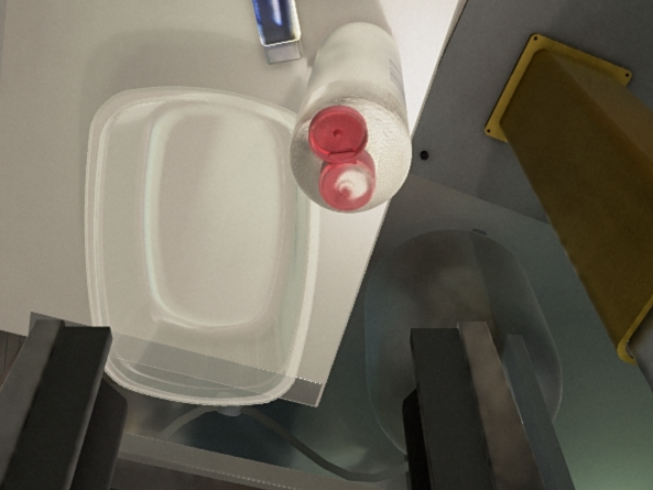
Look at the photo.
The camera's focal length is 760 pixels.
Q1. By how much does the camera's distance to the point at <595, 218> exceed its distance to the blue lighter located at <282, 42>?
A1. ~36.4 centimeters

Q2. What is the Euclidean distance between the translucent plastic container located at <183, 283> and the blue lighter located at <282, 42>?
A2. ~22.7 centimeters

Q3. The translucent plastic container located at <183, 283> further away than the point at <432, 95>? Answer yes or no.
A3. No

